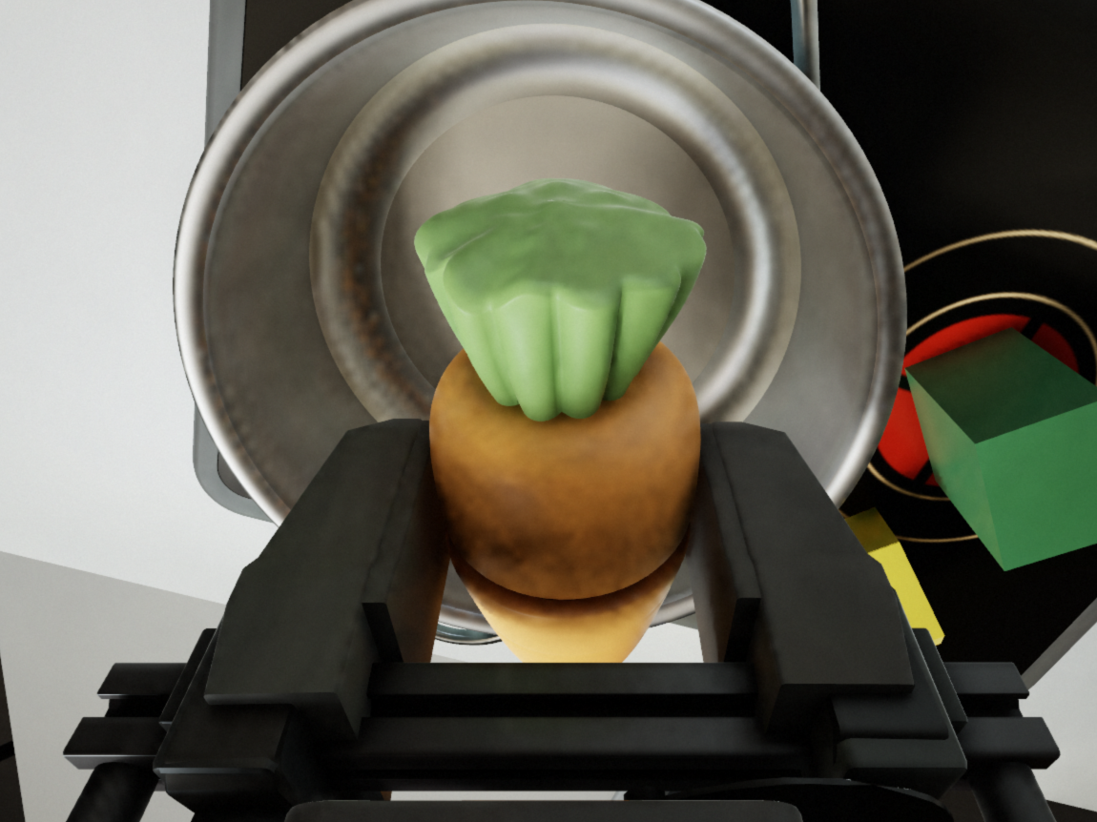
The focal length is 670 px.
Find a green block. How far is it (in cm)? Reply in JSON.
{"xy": [1040, 436], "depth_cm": 13.6}
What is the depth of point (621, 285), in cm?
6.5
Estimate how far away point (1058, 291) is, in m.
0.158
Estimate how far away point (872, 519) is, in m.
0.184
